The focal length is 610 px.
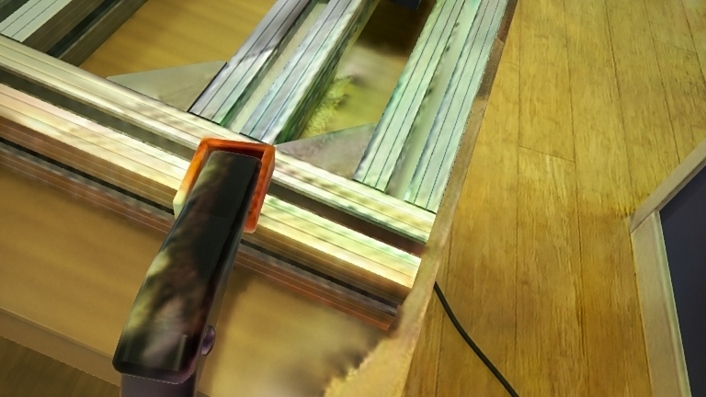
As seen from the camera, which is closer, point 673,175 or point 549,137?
point 673,175

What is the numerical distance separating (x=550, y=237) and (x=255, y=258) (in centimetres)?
111.3

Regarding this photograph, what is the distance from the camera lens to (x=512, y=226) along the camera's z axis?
1263 mm

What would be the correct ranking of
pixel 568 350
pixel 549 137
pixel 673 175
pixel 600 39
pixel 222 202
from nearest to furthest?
pixel 222 202 < pixel 568 350 < pixel 673 175 < pixel 549 137 < pixel 600 39

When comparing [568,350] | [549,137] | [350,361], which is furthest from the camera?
[549,137]

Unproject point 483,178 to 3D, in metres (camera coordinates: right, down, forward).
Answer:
(0.282, -0.043, 1.328)

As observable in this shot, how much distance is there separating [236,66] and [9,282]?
12.9cm

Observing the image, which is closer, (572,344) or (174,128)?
(174,128)

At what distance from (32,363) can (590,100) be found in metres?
1.366

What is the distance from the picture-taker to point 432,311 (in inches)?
43.44

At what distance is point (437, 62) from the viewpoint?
30.8 centimetres

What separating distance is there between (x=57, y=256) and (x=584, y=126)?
1.448m

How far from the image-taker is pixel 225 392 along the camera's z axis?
22.8cm

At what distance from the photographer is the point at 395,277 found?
8.97 inches

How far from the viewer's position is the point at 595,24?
1797 millimetres

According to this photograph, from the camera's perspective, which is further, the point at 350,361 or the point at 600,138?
the point at 600,138

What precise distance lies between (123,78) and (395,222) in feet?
0.431

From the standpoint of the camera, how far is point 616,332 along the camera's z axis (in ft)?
3.795

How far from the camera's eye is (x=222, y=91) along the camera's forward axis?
26.6 cm

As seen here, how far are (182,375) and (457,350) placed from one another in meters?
0.961

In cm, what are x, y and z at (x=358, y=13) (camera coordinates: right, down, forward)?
(0.3, -10.0, 33.0)

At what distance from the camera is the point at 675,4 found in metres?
1.966

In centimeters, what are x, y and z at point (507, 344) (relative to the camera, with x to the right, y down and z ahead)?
(27.7, 26.1, 109.4)
